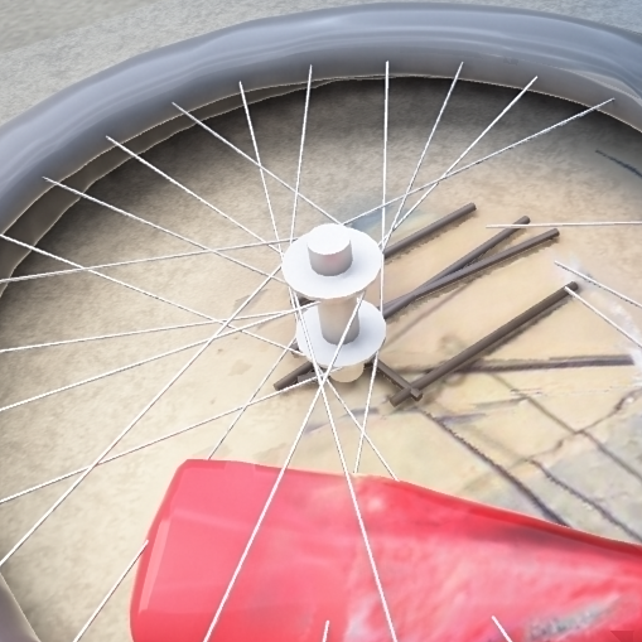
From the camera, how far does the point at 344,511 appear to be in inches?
14.28

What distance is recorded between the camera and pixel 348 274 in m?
0.406

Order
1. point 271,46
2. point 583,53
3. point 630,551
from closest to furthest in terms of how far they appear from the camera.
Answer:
point 630,551 → point 583,53 → point 271,46

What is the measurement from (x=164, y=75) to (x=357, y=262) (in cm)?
28.9

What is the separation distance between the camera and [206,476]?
1.259 feet

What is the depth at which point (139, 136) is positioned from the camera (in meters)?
0.655

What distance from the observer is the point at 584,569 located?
0.329m

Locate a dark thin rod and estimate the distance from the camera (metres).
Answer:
(450,271), 0.538 metres

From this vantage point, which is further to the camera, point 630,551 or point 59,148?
point 59,148

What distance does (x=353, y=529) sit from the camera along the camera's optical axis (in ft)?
1.157

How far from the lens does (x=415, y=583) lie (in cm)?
33.2

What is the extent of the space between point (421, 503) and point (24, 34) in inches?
30.45

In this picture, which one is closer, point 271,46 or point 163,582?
point 163,582

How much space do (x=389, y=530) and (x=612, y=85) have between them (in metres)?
0.364

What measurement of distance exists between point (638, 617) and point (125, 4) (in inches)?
33.35

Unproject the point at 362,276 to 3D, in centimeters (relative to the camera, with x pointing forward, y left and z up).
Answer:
(40.4, -2.2, 2.4)

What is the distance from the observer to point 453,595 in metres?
0.328

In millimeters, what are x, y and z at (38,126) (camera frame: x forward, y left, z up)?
(564, 217, 149)
